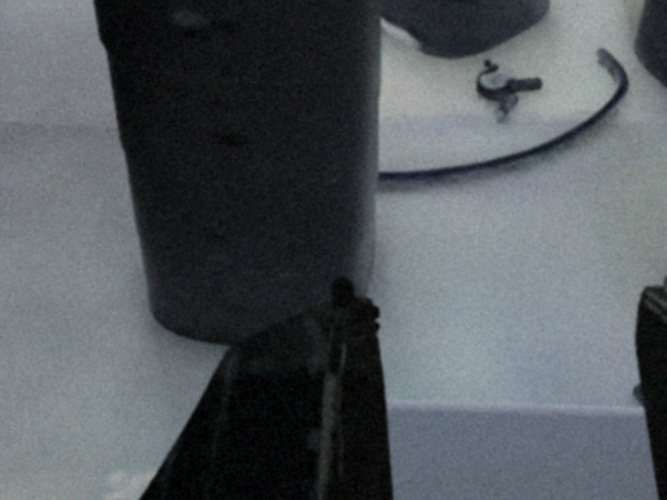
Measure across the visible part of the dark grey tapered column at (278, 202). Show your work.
Actual size ≈ 8.1 cm
Endpoints: (136, 229), (376, 184)
Apparent size = √((376 − 136)² + (229 − 184)²) = 244 px
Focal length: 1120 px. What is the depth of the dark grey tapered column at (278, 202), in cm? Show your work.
Depth = focal length × actual size / apparent size = 1120 × 8.1 / 244 = 37.2 cm
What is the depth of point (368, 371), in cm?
7.7
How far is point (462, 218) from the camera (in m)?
0.444
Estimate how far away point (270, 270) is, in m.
0.366
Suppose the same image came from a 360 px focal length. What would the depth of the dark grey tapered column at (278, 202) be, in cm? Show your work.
Depth = focal length × actual size / apparent size = 360 × 8.1 / 244 = 12.0 cm
